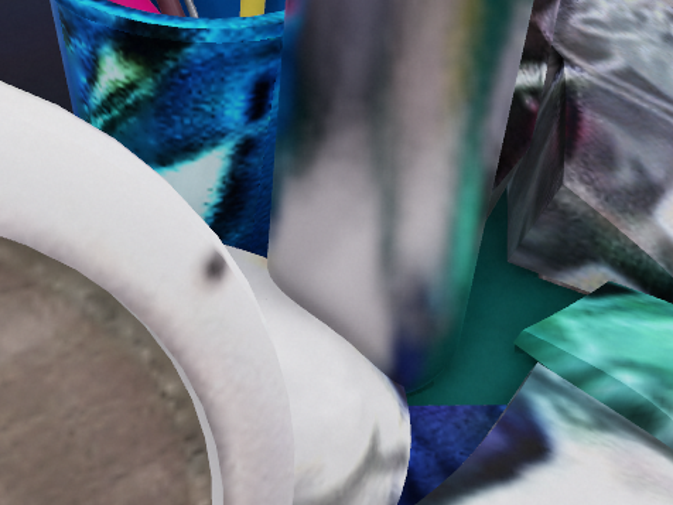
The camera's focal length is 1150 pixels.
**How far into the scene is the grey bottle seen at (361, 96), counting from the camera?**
about 314 millimetres

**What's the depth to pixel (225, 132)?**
about 384 millimetres

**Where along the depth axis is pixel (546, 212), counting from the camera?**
about 431 millimetres

